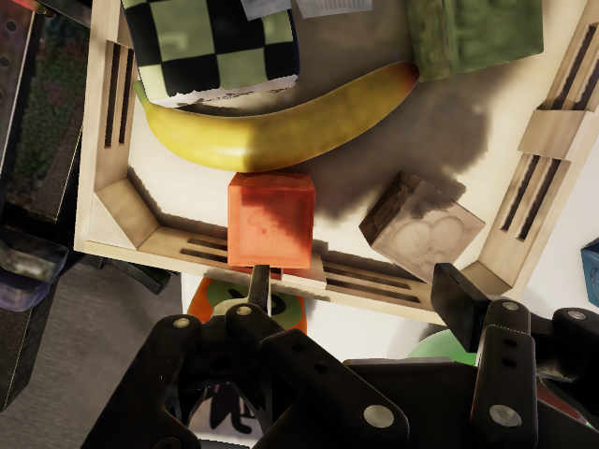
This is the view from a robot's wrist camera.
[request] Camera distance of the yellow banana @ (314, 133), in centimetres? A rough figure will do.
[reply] 23 centimeters
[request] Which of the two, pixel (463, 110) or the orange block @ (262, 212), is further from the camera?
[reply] pixel (463, 110)
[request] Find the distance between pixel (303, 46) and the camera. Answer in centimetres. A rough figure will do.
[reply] 25 centimeters
